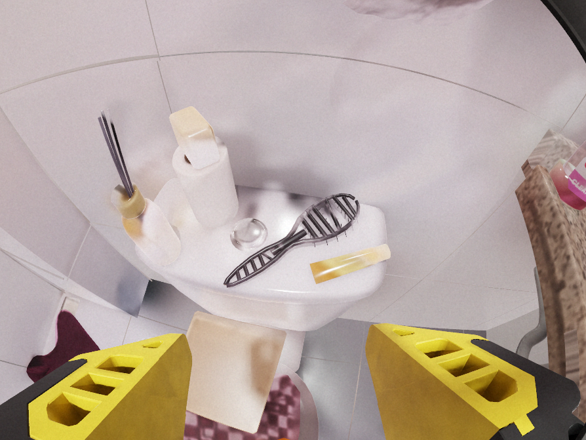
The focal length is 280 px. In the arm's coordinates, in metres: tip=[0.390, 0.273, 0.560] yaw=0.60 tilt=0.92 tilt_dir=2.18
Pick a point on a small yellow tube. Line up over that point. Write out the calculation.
Small yellow tube: pixel (347, 264)
Spot straight below the gripper: (280, 373)
Offset right in the picture ≈ 0.090 m
Offset up in the picture ≈ 0.120 m
Picture right, in the arm's axes = (cos(yaw), sin(yaw)) = (cos(0.60), sin(0.60)) = (0.825, 0.565)
Picture up, in the arm's axes = (-sin(yaw), cos(yaw)) = (-0.565, 0.825)
Move = offset right × picture right + offset up × picture up = 0.090 × (0.825, 0.565) + 0.120 × (-0.565, 0.825) = (0.006, 0.150) m
Goal = tip + move = (0.390, 0.273) + (0.006, 0.150) = (0.396, 0.423) m
Length of the move = √(0.006² + 0.150²) = 0.150 m
Lined up already (within 0.02 m)? 0.150 ≥ 0.02, so no
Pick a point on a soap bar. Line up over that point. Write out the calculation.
Soap bar: pixel (200, 155)
Spot straight below the gripper: (280, 373)
Offset right in the picture ≈ -0.074 m
Offset up in the picture ≈ 0.201 m
Picture right, in the arm's axes = (cos(yaw), sin(yaw)) = (cos(0.60), sin(0.60)) = (0.825, 0.565)
Picture up, in the arm's axes = (-sin(yaw), cos(yaw)) = (-0.565, 0.825)
Move = offset right × picture right + offset up × picture up = -0.074 × (0.825, 0.565) + 0.201 × (-0.565, 0.825) = (-0.175, 0.124) m
Goal = tip + move = (0.390, 0.273) + (-0.175, 0.124) = (0.215, 0.397) m
Length of the move = √((-0.175)² + 0.124²) = 0.214 m
Lined up already (within 0.02 m)? 0.214 ≥ 0.02, so no
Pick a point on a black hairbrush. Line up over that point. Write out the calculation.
Black hairbrush: pixel (287, 244)
Spot straight below the gripper: (280, 373)
Offset right in the picture ≈ 0.017 m
Offset up in the picture ≈ 0.152 m
Picture right, in the arm's axes = (cos(yaw), sin(yaw)) = (cos(0.60), sin(0.60)) = (0.825, 0.565)
Picture up, in the arm's axes = (-sin(yaw), cos(yaw)) = (-0.565, 0.825)
Move = offset right × picture right + offset up × picture up = 0.017 × (0.825, 0.565) + 0.152 × (-0.565, 0.825) = (-0.072, 0.135) m
Goal = tip + move = (0.390, 0.273) + (-0.072, 0.135) = (0.318, 0.408) m
Length of the move = √((-0.072)² + 0.135²) = 0.153 m
Lined up already (within 0.02 m)? 0.153 ≥ 0.02, so no
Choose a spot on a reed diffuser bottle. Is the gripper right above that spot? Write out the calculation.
Reed diffuser bottle: pixel (140, 211)
Spot straight below the gripper: (280, 373)
Offset right in the picture ≈ -0.141 m
Offset up in the picture ≈ 0.151 m
Picture right, in the arm's axes = (cos(yaw), sin(yaw)) = (cos(0.60), sin(0.60)) = (0.825, 0.565)
Picture up, in the arm's axes = (-sin(yaw), cos(yaw)) = (-0.565, 0.825)
Move = offset right × picture right + offset up × picture up = -0.141 × (0.825, 0.565) + 0.151 × (-0.565, 0.825) = (-0.202, 0.045) m
Goal = tip + move = (0.390, 0.273) + (-0.202, 0.045) = (0.188, 0.318) m
Length of the move = √((-0.202)² + 0.045²) = 0.207 m
Lined up (within 0.02 m)? 0.207 ≥ 0.02, so no
